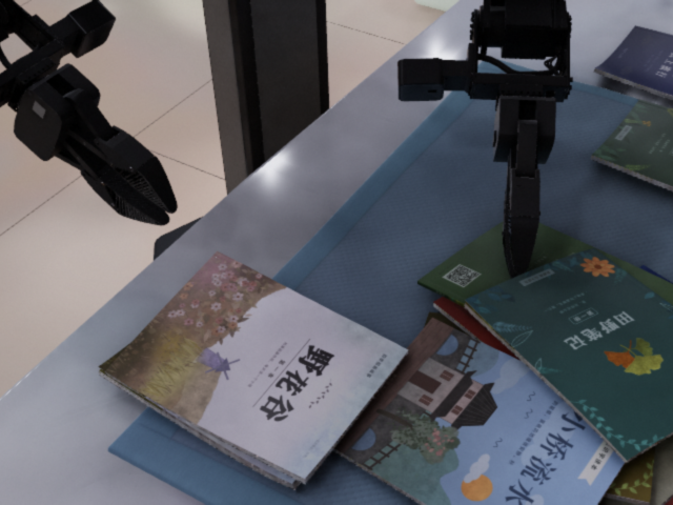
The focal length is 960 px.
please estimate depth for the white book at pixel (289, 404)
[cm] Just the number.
83.1
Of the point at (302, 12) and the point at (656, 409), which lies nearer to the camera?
point at (656, 409)
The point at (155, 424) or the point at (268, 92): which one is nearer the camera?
point at (155, 424)
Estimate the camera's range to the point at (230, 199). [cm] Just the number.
110.0
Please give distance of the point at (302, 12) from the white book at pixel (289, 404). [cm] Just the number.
65.7
